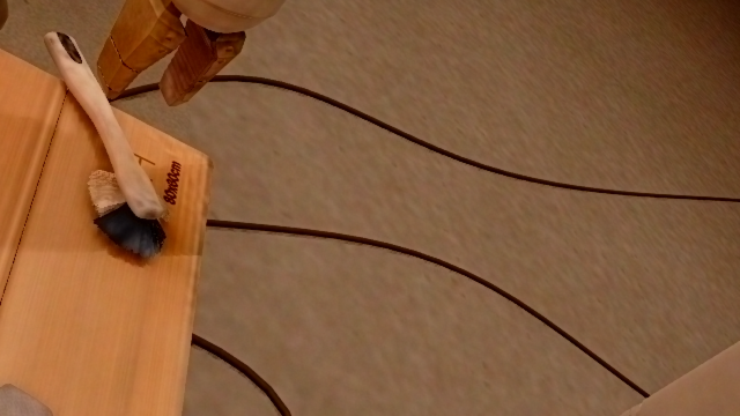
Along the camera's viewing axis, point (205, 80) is 792 mm out.
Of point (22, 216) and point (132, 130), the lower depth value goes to point (22, 216).
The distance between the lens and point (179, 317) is 780 mm.
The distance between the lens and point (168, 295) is 787 mm.
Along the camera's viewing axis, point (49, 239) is 745 mm out.
